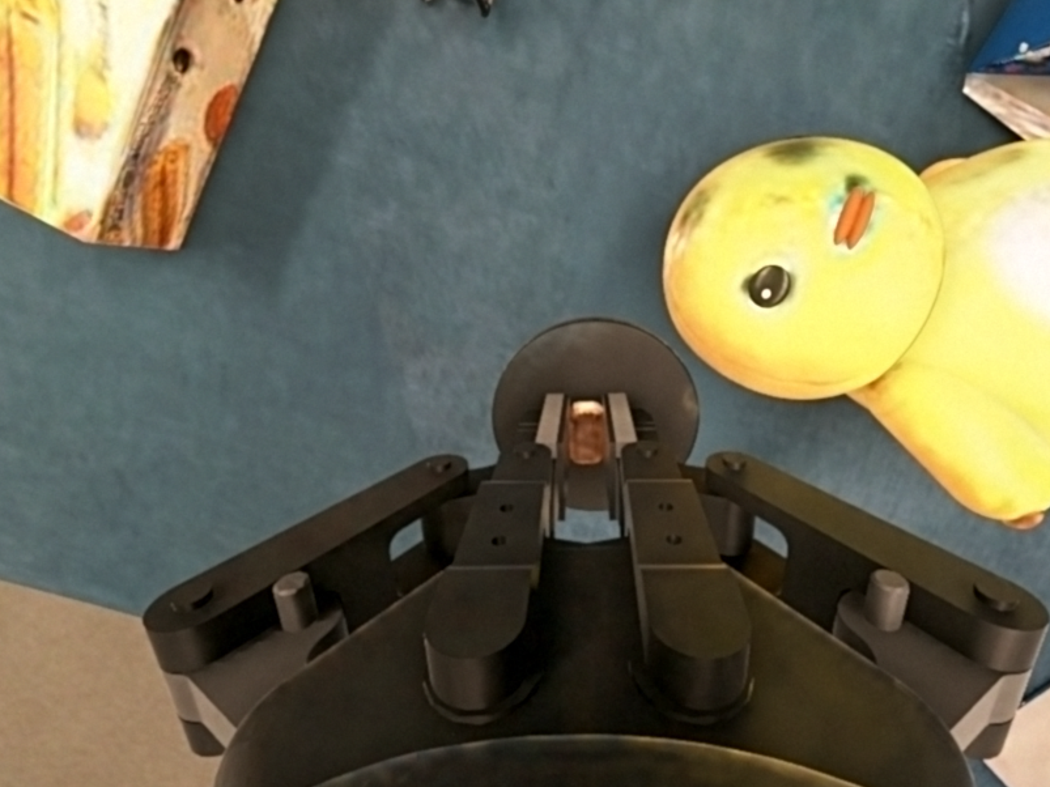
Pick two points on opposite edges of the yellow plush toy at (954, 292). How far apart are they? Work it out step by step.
True span: about 12.3 cm
Endpoints: (954, 159), (954, 498)
Apparent span = 498 - 159 = 339 px
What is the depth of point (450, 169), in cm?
24.3
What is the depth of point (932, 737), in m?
0.056
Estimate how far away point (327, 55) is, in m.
0.233
